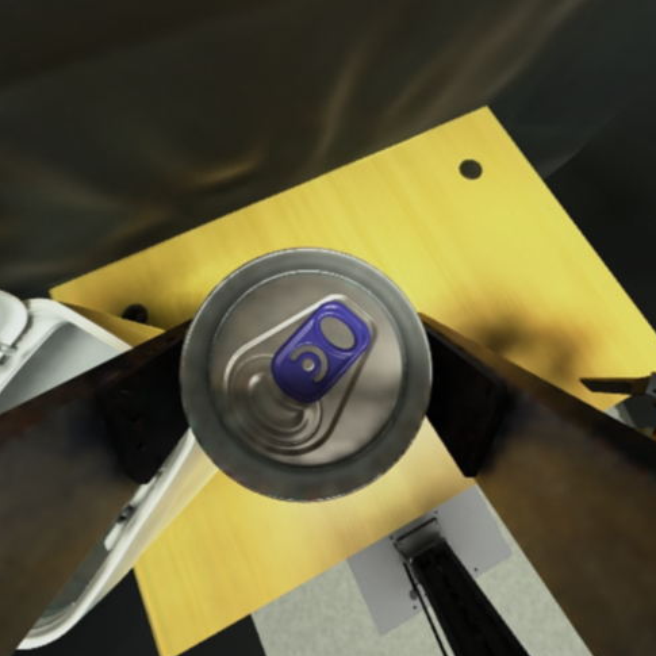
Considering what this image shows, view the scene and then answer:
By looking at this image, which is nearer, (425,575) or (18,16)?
(18,16)

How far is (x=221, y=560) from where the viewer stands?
1.324 ft

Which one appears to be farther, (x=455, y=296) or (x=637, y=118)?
(x=637, y=118)

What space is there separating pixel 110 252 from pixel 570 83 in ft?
4.024

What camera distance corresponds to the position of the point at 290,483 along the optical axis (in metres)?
0.046

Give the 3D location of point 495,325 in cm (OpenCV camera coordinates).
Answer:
(38.1, -0.5, 51.4)

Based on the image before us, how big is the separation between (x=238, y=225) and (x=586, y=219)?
1.347 meters

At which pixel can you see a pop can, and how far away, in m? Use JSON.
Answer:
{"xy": [348, 360], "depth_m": 0.051}

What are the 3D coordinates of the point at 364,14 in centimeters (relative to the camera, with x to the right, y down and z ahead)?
(4.3, -38.4, 28.2)

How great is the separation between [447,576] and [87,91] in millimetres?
1254

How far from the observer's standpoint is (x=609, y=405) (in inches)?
19.22

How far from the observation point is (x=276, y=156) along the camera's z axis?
1.446 feet

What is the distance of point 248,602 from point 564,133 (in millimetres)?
1487

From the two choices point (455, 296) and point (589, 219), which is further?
point (589, 219)

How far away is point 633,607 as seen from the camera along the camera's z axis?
23 millimetres

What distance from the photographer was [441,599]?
613mm

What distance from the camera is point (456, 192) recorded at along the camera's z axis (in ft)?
1.896

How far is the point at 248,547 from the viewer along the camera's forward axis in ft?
1.344
